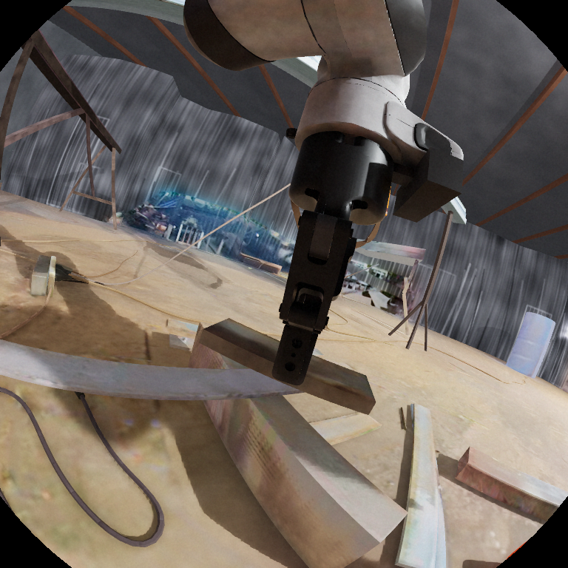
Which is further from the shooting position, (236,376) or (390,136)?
(236,376)

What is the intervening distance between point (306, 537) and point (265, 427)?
114mm

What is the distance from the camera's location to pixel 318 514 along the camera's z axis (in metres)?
0.125

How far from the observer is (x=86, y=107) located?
2.788 ft

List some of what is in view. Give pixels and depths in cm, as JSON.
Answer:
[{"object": "flat bar", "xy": [421, 517], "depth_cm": 16.3}, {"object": "electrical connector", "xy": [58, 272], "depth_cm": 41.4}, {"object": "long grey metal bar", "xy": [191, 379], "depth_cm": 21.9}, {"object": "dark brown stand", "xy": [89, 117], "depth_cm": 98.1}, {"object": "thick rectangular bar", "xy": [288, 488], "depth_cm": 15.5}]

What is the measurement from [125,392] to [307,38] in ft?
0.976

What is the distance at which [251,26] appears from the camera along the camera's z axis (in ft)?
0.309

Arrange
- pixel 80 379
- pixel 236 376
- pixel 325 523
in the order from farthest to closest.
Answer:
pixel 236 376 → pixel 80 379 → pixel 325 523

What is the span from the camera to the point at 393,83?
5.00 inches

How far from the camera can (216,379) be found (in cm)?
23.5

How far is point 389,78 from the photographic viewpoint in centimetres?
12.3

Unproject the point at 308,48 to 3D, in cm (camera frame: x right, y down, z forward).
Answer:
(1.7, -16.2, 11.2)

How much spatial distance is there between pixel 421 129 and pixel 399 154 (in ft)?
0.090

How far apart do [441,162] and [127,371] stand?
302 millimetres

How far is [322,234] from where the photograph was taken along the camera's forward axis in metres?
0.112

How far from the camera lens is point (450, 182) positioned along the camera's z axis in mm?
117

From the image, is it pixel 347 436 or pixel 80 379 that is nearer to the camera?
pixel 80 379

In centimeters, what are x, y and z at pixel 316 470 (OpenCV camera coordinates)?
(2.5, 14.5, 15.0)
